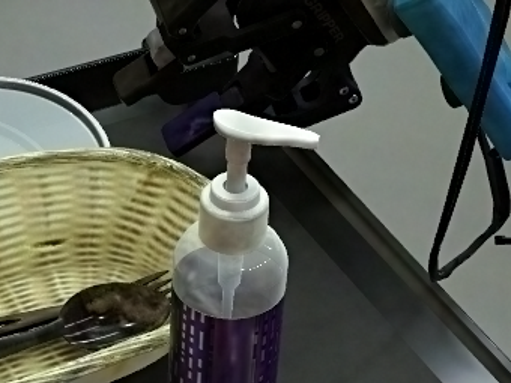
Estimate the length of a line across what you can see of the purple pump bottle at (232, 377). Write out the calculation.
Real size ~ 4.6 cm
Edges: (168, 373), (276, 380)
Apparent size = sqrt((276 - 168)**2 + (380 - 373)**2) = 108 px
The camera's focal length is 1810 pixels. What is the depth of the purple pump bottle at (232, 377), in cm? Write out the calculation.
Depth = focal length * real size / apparent size = 1810 * 4.6 / 108 = 77.1 cm
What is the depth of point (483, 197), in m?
2.316
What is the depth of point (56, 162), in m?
0.929
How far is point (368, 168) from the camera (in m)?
2.356
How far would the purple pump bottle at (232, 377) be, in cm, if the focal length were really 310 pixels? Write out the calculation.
Depth = focal length * real size / apparent size = 310 * 4.6 / 108 = 13.2 cm
